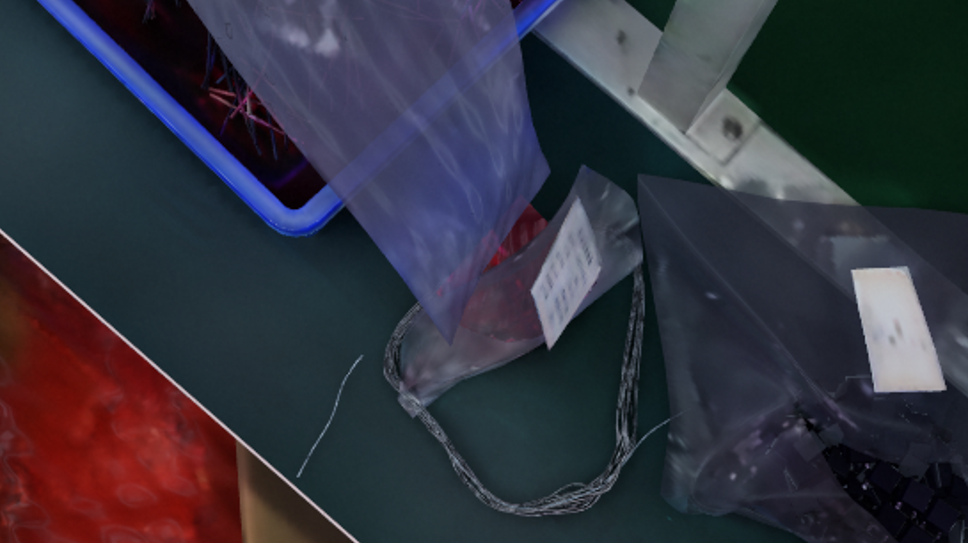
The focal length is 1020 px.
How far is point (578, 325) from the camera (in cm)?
59.1
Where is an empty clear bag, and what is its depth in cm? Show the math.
Position in the image: (361, 77)
Opposite edges: (305, 157), (513, 10)
Apparent size = sqrt((513 - 305)^2 + (157 - 10)^2) = 255 px
Real size ≈ 12.7 cm
Distance from the camera = focal length * real size / apparent size = 1020 * 12.7 / 255 = 50.8 cm
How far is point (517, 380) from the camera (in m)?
0.581
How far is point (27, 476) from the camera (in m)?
1.136
